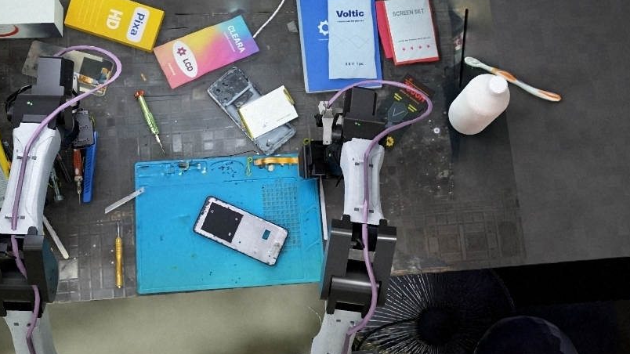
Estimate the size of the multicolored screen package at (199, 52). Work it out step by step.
Physical size: about 18.4 cm
Edge pixels: (162, 69), (249, 31)
Size in pixels = sqrt((249 - 162)^2 + (69 - 31)^2) = 95 px
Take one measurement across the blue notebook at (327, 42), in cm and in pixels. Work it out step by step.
Physical size: about 15.1 cm
Edge pixels: (300, 45), (378, 38)
Size in pixels = sqrt((378 - 300)^2 + (45 - 38)^2) = 78 px
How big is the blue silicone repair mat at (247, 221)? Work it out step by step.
Physical size: about 33.8 cm
Edge pixels: (136, 228), (320, 218)
Size in pixels = sqrt((320 - 136)^2 + (228 - 218)^2) = 184 px
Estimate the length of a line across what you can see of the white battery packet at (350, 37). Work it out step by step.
Physical size: about 8.6 cm
Edge pixels: (329, 38), (373, 37)
Size in pixels = sqrt((373 - 329)^2 + (38 - 37)^2) = 44 px
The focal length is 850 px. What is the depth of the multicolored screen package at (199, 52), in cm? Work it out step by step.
Depth = focal length * physical size / size in pixels = 850 * 18.4 / 95 = 164.6 cm
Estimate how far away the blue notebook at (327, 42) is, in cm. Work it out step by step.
Depth = focal length * physical size / size in pixels = 850 * 15.1 / 78 = 164.6 cm
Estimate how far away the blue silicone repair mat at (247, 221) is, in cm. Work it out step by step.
Depth = focal length * physical size / size in pixels = 850 * 33.8 / 184 = 156.1 cm
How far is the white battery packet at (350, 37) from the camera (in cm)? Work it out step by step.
Depth = focal length * physical size / size in pixels = 850 * 8.6 / 44 = 166.1 cm
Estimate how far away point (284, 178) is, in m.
1.590
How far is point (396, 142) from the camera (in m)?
1.614
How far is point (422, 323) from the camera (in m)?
1.777
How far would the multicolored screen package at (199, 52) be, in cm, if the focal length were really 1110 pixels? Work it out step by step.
Depth = focal length * physical size / size in pixels = 1110 * 18.4 / 95 = 215.0 cm
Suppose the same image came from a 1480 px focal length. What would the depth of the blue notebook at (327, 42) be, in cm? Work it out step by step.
Depth = focal length * physical size / size in pixels = 1480 * 15.1 / 78 = 286.5 cm
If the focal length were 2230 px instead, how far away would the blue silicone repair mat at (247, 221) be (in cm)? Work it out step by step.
Depth = focal length * physical size / size in pixels = 2230 * 33.8 / 184 = 409.6 cm
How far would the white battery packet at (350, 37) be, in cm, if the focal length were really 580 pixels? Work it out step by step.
Depth = focal length * physical size / size in pixels = 580 * 8.6 / 44 = 113.4 cm
